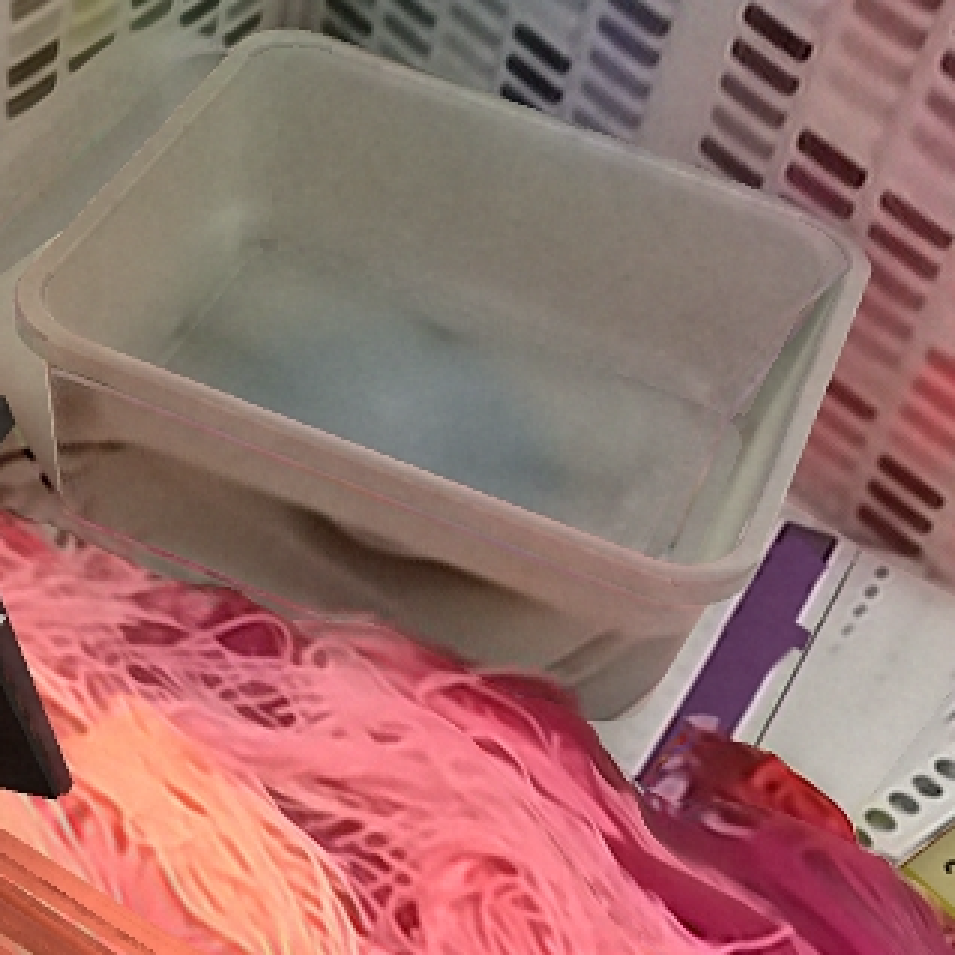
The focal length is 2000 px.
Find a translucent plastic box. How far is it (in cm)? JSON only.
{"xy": [516, 462], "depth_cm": 75.7}
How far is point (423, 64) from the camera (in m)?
0.892
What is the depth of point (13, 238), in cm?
83.9
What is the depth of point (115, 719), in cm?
54.8
